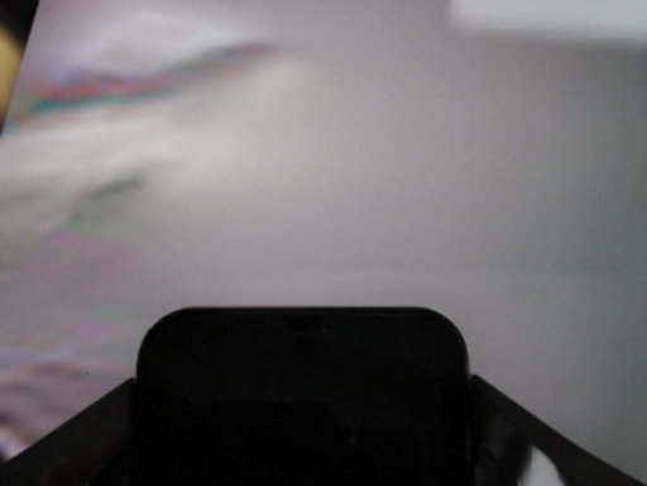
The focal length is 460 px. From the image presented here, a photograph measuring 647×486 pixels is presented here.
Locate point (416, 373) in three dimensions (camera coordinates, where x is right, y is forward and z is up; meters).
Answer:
(0.020, 0.100, -0.029)

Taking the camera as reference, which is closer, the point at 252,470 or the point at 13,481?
the point at 13,481

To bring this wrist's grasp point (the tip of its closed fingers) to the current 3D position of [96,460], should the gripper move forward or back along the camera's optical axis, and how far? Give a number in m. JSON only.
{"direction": "back", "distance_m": 0.026}

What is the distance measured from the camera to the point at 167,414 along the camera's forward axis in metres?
0.097

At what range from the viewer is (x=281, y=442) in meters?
0.097

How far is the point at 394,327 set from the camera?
0.333 ft

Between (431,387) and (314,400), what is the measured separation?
0.084ft

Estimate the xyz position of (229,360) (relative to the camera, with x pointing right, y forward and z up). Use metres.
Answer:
(-0.020, 0.099, -0.025)

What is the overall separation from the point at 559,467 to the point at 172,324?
0.250 feet

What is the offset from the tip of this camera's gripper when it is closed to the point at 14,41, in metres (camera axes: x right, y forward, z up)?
(-0.082, 0.020, 0.092)

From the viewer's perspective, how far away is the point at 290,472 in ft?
0.317

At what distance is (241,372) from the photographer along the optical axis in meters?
0.099

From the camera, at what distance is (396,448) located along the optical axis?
9.8cm

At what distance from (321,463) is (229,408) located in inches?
0.89

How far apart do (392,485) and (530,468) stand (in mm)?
32

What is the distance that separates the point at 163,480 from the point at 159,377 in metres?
0.021

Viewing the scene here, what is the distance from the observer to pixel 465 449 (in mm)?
98

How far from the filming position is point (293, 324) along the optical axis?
10.1cm

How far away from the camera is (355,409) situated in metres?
0.099

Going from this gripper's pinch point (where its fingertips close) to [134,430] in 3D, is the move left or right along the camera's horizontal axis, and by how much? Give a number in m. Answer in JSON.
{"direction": "left", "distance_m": 0.035}

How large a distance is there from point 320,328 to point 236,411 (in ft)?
0.082

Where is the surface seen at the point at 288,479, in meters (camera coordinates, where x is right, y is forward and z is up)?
(-0.007, 0.096, -0.049)

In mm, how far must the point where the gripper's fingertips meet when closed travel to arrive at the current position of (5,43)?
123

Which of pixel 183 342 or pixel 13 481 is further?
pixel 183 342
